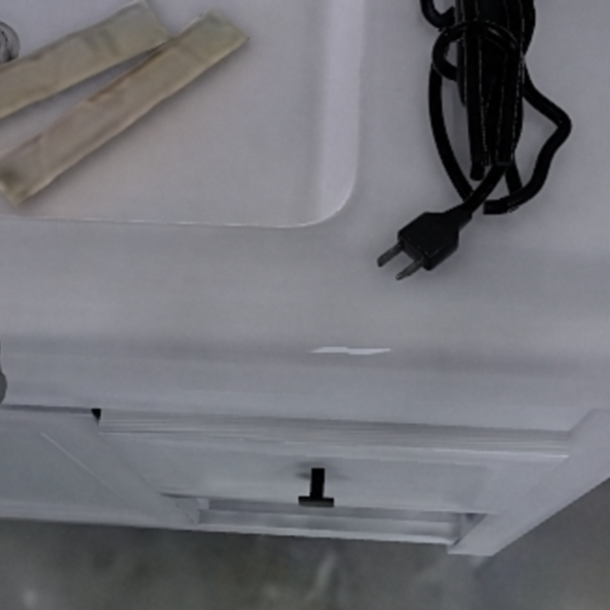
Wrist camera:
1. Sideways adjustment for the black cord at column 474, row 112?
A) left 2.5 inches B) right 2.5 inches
B
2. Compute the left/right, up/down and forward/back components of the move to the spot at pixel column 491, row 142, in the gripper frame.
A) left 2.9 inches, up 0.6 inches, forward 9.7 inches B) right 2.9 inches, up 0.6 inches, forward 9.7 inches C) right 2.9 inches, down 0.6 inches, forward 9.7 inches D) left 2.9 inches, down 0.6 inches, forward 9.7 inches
C
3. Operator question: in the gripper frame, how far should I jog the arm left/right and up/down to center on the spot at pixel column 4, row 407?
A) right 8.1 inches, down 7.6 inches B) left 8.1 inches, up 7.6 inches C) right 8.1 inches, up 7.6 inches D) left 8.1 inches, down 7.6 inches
D
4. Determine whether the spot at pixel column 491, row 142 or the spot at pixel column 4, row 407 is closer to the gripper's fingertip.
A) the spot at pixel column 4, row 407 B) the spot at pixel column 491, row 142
B
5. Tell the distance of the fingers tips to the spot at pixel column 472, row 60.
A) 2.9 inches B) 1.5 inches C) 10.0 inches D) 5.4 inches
C
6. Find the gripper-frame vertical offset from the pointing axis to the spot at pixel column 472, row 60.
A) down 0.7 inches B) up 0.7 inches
B
